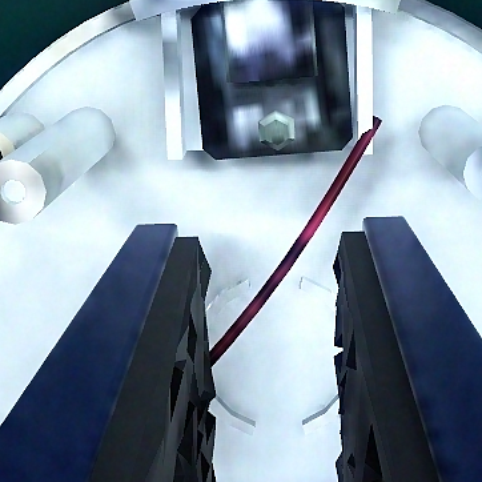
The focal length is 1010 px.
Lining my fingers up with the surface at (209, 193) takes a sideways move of 0.3 inches left.
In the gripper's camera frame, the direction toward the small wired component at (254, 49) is up.
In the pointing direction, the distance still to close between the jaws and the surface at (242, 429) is 0.8 inches.
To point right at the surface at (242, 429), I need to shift 0.1 inches left and 0.7 inches down.
